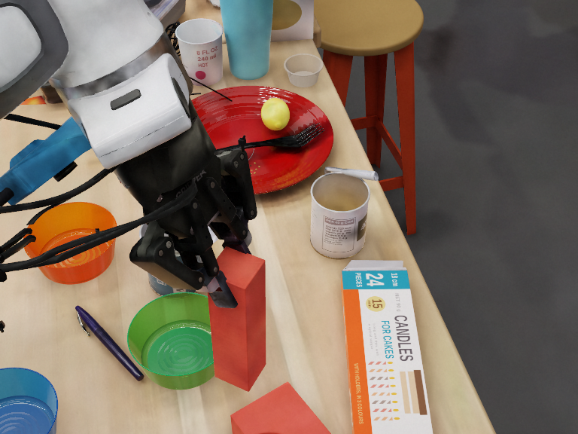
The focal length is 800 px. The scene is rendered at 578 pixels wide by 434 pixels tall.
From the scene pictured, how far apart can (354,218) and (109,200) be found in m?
0.37

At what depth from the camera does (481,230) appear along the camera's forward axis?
2489 millimetres

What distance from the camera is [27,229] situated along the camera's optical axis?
0.57m

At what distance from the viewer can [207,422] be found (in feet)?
2.89

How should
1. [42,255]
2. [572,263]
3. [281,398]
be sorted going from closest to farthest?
[42,255] < [281,398] < [572,263]

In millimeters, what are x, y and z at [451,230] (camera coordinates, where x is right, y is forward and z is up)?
(509, 2487, -43)

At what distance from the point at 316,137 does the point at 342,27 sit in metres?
0.88

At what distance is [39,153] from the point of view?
58.0 centimetres

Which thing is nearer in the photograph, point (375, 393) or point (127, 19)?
point (127, 19)

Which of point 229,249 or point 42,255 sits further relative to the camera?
point 229,249

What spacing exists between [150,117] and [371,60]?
1.92 meters

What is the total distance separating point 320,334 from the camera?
96.6cm

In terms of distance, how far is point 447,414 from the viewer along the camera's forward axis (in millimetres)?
886

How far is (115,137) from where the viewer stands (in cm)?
49.7

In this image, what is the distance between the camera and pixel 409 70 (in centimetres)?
208.6

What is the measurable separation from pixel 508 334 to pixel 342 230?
134.2 centimetres

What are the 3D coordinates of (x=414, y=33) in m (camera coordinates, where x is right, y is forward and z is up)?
(0.314, 1.993, 0.459)
